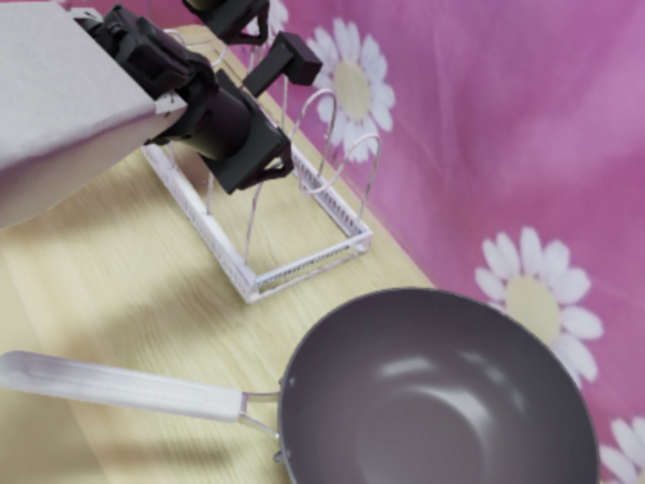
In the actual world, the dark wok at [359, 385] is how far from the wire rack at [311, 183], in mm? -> Roughly 335 mm
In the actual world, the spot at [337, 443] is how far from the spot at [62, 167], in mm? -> Roughly 412 mm
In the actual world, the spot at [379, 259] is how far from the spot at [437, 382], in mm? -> Roughly 201 mm
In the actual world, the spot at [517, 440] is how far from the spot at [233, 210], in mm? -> Roughly 470 mm
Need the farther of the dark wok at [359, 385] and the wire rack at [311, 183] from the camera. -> The wire rack
